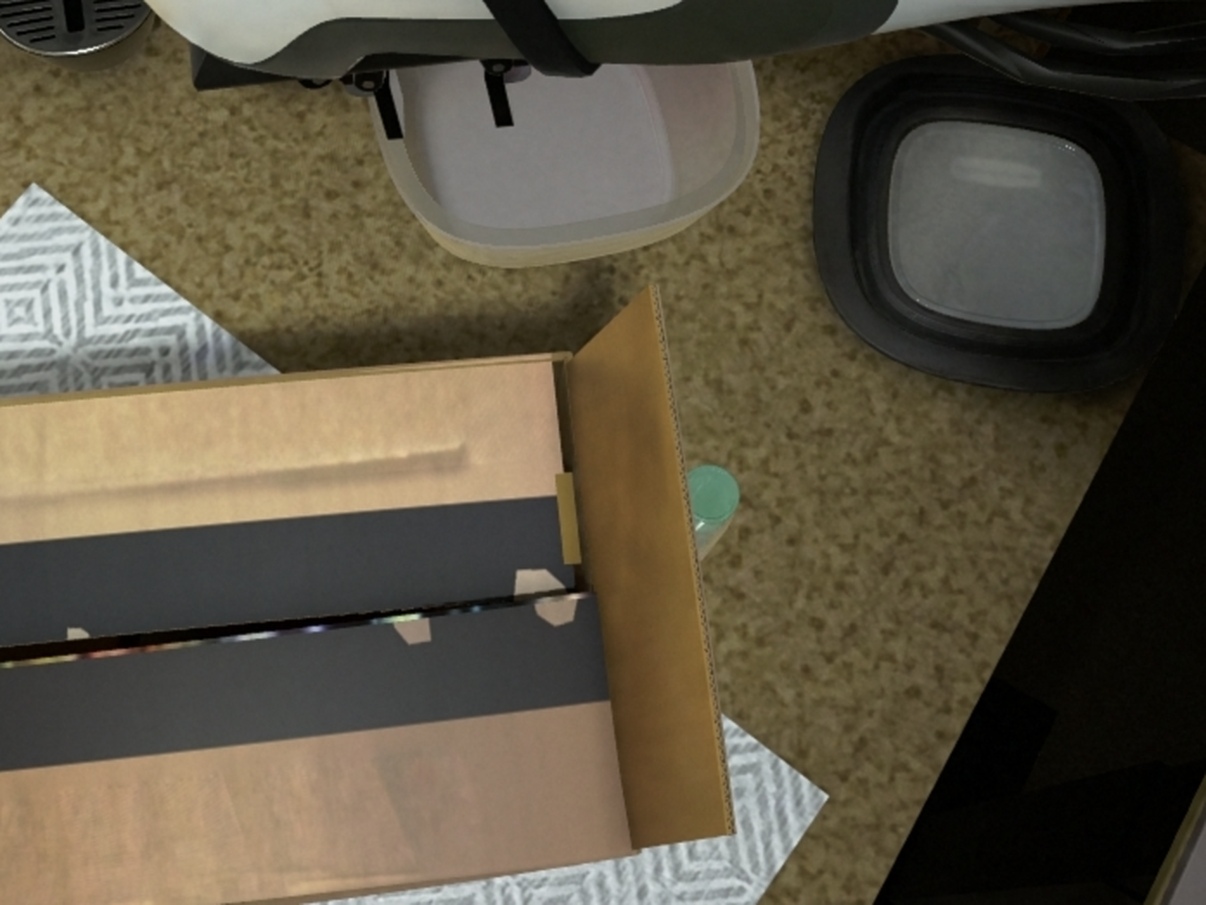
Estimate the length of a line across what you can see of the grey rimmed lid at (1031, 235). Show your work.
True size ~ 18.2 cm
Edges: (813, 181), (1183, 273)
Size in pixels = sqrt((1183 - 813)**2 + (273 - 181)**2) = 381 px
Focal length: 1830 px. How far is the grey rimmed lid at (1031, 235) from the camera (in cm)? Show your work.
Depth = focal length * true size / size in pixels = 1830 * 18.2 / 381 = 87.4 cm
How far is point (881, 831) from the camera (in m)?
0.818
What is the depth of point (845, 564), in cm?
85.2
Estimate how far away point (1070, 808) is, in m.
1.173
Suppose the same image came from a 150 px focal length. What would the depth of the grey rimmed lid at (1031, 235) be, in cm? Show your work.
Depth = focal length * true size / size in pixels = 150 * 18.2 / 381 = 7.2 cm
